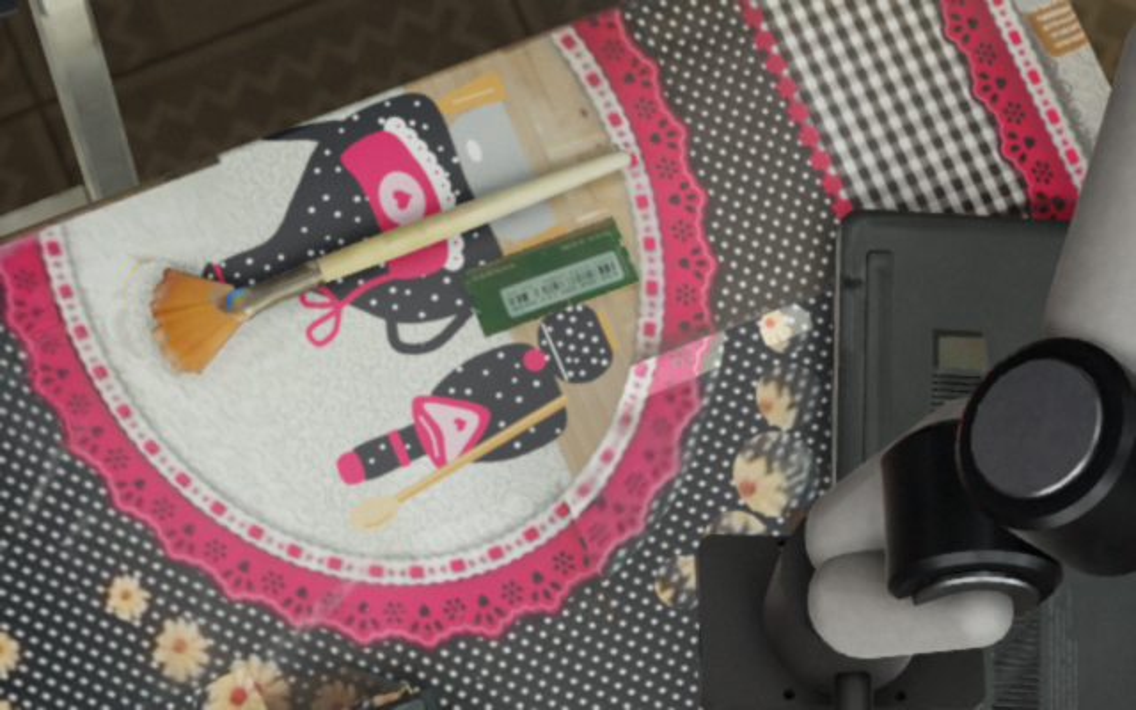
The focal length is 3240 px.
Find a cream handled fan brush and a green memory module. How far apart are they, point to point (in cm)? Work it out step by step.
Cream handled fan brush: pixel (183, 331), depth ~ 133.7 cm
Green memory module: pixel (515, 279), depth ~ 135.6 cm
Offset in the image plane ~ 13.8 cm
Depth offset = 135.6 - 133.7 = 1.9 cm
Straight-line distance = sqrt(offset in the image plane**2 + depth offset**2) = sqrt(13.8**2 + 1.9**2) = 13.9 cm
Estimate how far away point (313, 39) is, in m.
2.16
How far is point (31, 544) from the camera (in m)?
1.32
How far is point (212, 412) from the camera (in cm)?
133.7
